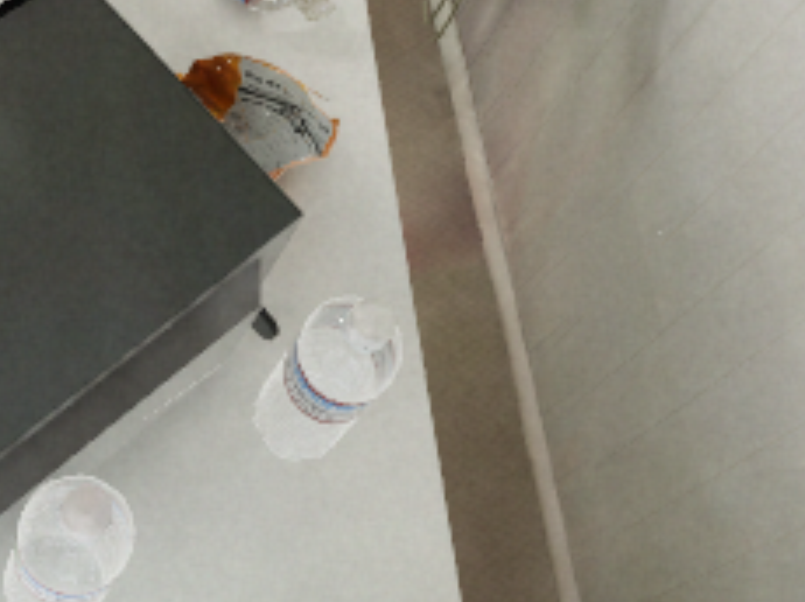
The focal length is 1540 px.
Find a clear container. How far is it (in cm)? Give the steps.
Location: (54, 533)
Endpoints: (18, 531), (115, 580)
Size in the image = sqrt((115 - 18)^2 + (580 - 531)^2) = 109 px
Physical size: about 5.9 cm
Depth = focal length * physical size / size in the image = 1540 * 5.9 / 109 = 83.4 cm
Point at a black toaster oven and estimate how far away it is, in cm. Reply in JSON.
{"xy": [50, 285], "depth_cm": 83.3}
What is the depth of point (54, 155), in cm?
86.4
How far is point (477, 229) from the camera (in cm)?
201.5
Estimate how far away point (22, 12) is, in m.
0.896
